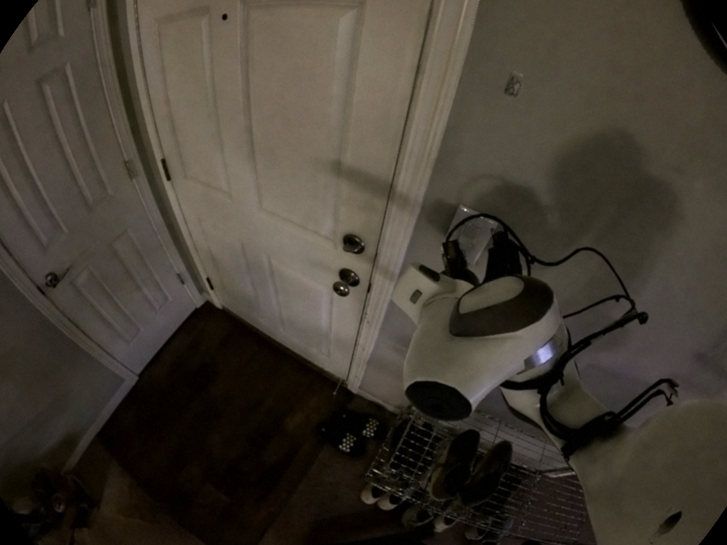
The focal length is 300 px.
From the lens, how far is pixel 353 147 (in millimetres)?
549

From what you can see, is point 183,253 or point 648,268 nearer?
point 648,268

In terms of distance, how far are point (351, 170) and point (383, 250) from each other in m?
0.20

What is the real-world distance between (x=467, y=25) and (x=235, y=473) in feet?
5.93

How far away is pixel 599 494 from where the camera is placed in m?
0.09

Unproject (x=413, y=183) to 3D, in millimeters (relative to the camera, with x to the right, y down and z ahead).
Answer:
(91, -163, 519)

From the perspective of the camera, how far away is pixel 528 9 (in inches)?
9.22

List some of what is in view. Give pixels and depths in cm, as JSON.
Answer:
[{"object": "slide sandal", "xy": [355, 448], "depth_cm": 132.3}, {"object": "brown shoe", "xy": [456, 459], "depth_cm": 78.4}, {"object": "shoe rack", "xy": [563, 543], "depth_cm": 63.0}]

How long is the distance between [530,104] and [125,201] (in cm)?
141.2

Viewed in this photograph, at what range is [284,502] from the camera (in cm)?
111.3

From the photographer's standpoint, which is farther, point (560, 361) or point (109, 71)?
point (109, 71)

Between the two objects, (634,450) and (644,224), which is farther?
(644,224)

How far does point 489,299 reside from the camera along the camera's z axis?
0.859ft

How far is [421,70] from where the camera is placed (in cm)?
38.2

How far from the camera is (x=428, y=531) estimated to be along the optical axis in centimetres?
103.7

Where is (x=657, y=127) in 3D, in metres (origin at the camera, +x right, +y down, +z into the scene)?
(0.420, -0.210, 0.232)

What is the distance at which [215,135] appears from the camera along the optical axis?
704 millimetres

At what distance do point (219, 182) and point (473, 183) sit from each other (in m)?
0.76
